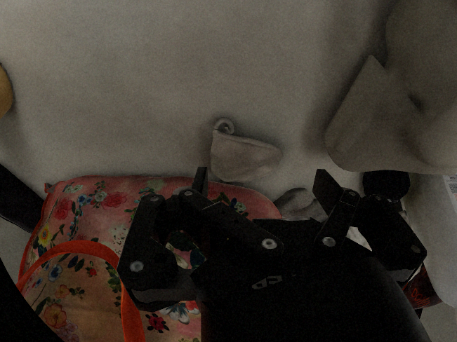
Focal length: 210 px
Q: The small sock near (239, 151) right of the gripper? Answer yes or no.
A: no
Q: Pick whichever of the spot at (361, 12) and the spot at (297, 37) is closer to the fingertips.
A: the spot at (297, 37)
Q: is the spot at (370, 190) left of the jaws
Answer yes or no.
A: no
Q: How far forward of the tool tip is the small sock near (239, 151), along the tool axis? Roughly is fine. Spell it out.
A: five centimetres
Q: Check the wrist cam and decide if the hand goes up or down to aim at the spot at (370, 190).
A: down
